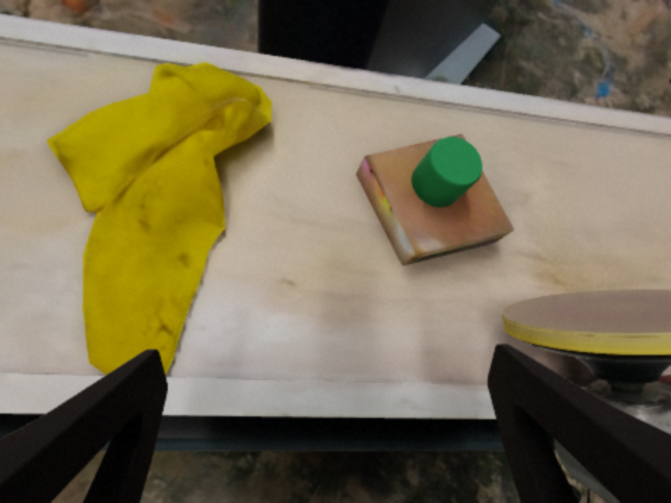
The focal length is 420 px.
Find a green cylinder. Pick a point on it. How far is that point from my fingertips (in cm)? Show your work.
Where the fingertips would meet: at (329, 365), depth ~ 10.9 cm
Green cylinder: at (450, 178), depth ~ 20.8 cm
Ahead = object depth - fingertip depth = 20.8 - 10.9 = 9.9 cm
Right of the fingertips ~ 5.9 cm
Down from the fingertips ~ -6.6 cm
Total distance = sqrt(ahead**2 + right**2 + down**2) = sqrt(9.9**2 + 5.9**2 + (-6.6)**2) = 13.3 cm
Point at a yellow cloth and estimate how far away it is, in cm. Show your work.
Pixel: (162, 186)
Edges: (82, 315), (185, 67)
Span in the image = sqrt((185 - 82)**2 + (315 - 67)**2) = 269 px
True span ~ 14.3 cm
Depth = focal length * true span / span in the image = 420 * 14.3 / 269 = 22.3 cm
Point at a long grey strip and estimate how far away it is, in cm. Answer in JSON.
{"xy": [470, 48], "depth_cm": 124.0}
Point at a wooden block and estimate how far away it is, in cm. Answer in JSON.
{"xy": [471, 222], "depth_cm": 23.0}
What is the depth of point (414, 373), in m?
0.215
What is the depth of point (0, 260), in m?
0.197
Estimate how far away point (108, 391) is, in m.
0.081
